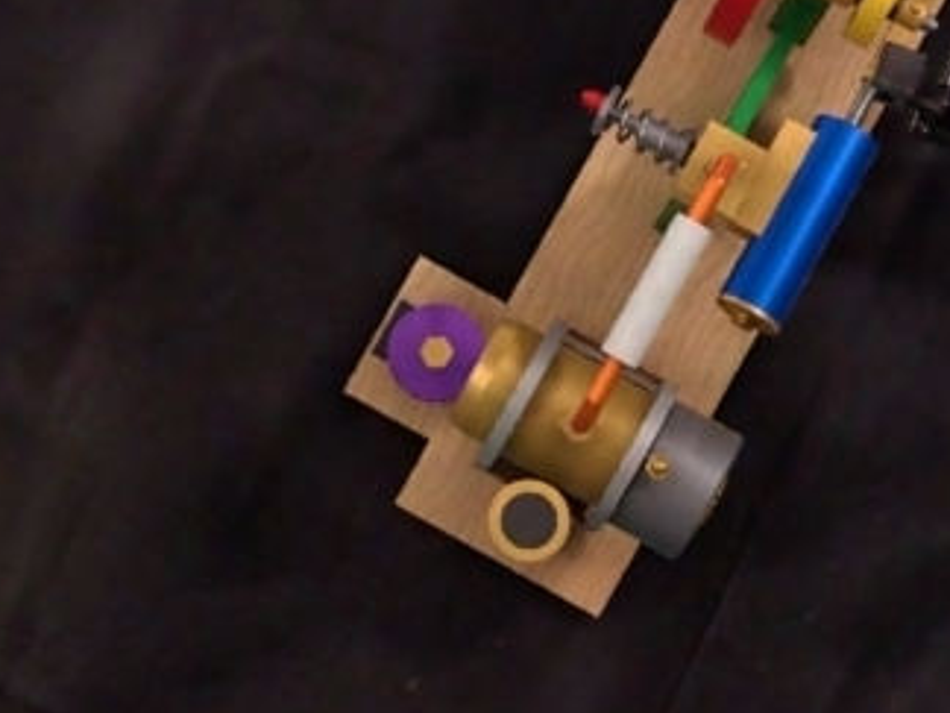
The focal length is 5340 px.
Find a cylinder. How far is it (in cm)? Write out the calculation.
Pixel: (793, 233)
Edges: (730, 319), (840, 117)
Apparent size = sqrt((840 - 730)**2 + (319 - 117)**2) = 230 px
True size ~ 9.1 cm
Distance from the camera = focal length * true size / apparent size = 5340 * 9.1 / 230 = 211.3 cm
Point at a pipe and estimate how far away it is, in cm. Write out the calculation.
Pixel: (684, 233)
Edges: (571, 442), (735, 150)
Apparent size = sqrt((735 - 571)**2 + (442 - 150)**2) = 335 px
True size ~ 13.0 cm
Distance from the camera = focal length * true size / apparent size = 5340 * 13.0 / 335 = 207.2 cm
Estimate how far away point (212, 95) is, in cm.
220.8
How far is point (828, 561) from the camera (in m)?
2.22
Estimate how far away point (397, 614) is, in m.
2.21
